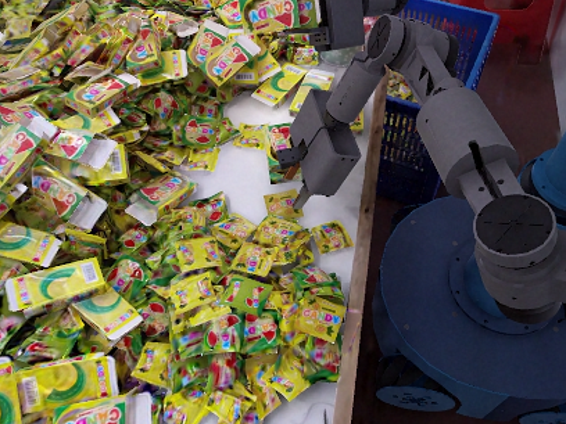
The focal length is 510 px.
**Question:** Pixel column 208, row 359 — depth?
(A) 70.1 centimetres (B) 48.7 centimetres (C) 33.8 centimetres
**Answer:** A

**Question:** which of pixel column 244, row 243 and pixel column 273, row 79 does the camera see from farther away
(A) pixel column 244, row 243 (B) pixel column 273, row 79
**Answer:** B

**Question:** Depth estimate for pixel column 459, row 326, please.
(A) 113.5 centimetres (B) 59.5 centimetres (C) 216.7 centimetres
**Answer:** A

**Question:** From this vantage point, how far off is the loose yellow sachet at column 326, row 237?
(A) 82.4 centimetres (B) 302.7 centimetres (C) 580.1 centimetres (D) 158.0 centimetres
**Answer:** A

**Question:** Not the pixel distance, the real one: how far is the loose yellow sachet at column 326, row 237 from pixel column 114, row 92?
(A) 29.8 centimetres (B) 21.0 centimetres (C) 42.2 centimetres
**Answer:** C

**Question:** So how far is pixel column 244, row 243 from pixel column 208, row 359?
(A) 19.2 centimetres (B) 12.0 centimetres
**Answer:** A

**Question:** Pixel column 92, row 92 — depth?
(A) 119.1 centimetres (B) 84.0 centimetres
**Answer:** B

